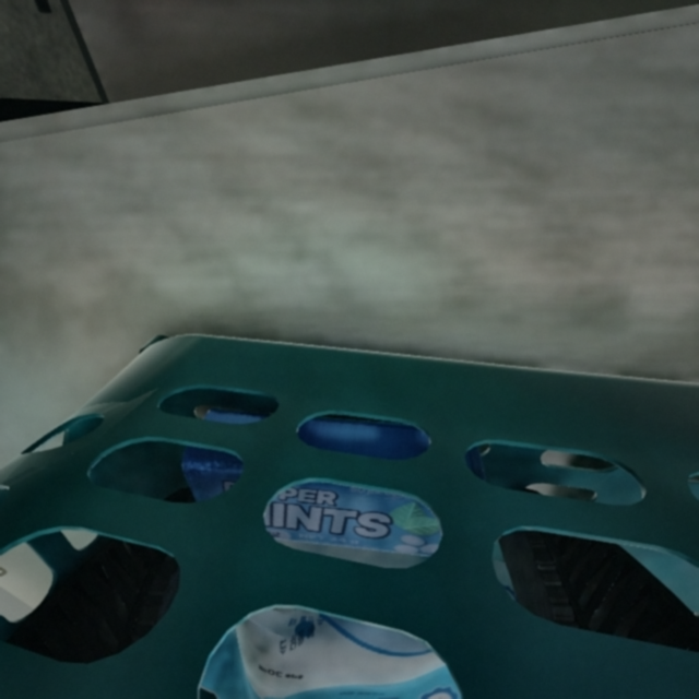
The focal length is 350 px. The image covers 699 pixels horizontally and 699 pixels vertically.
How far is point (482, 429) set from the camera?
0.066m

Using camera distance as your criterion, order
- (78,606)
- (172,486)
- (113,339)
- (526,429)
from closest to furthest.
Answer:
1. (526,429)
2. (78,606)
3. (113,339)
4. (172,486)

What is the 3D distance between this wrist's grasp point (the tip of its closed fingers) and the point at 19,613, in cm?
33.9

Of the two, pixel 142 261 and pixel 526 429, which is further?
pixel 142 261

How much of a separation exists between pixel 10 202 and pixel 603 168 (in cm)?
14.1

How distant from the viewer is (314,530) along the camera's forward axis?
10.1 cm

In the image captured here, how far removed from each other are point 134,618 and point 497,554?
0.124 meters

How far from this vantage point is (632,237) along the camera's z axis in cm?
7.8

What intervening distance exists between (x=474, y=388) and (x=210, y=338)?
67mm

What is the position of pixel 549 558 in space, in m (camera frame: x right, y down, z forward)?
(0.053, 0.055, 0.092)

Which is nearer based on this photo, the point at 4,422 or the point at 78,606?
the point at 78,606

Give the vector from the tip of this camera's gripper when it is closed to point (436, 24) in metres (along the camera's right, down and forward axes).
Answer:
(0.035, -0.191, 0.031)

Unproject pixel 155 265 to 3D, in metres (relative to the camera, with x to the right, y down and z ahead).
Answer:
(-0.053, -0.023, 0.095)

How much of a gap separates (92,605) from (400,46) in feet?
0.762

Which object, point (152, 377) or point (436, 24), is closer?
point (152, 377)

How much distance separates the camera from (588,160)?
0.231 feet

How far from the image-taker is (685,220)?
7.4 centimetres

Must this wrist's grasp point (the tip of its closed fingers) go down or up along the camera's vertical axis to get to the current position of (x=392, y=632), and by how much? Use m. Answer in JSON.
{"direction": "down", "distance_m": 0.038}

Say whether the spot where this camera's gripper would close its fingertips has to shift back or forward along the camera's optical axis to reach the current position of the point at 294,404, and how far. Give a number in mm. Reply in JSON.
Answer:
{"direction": "back", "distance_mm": 46}

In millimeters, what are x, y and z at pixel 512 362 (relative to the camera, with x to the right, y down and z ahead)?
(47, 4, 99)

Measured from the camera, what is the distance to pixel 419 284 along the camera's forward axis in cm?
8.9

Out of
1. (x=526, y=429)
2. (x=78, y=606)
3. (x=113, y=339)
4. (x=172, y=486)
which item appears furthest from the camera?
(x=172, y=486)

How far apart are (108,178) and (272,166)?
4.1 centimetres

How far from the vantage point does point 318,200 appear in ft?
0.265

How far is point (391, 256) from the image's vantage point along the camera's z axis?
0.086 m

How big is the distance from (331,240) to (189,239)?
0.037m

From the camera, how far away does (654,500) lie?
0.171 ft
